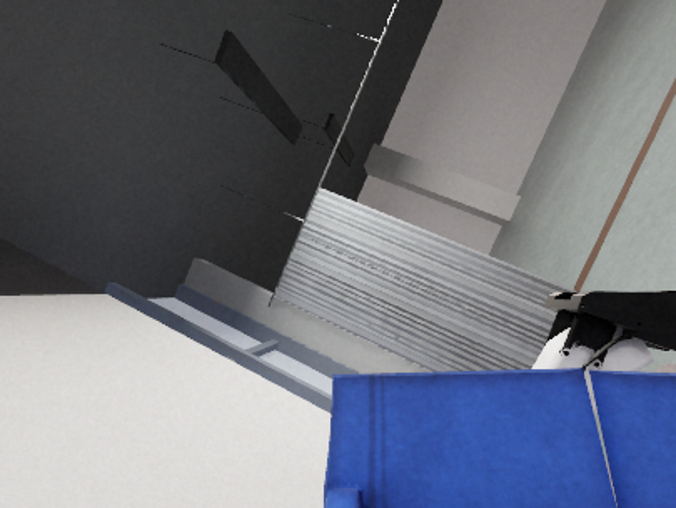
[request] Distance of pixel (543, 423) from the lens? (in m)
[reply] 0.091 meters
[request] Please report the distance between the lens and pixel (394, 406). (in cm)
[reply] 10.5 centimeters
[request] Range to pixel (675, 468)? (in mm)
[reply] 82 millimeters
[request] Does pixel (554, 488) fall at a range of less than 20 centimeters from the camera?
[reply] Yes
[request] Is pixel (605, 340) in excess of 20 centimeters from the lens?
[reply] Yes
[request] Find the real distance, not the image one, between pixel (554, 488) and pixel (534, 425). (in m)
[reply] 0.016 meters
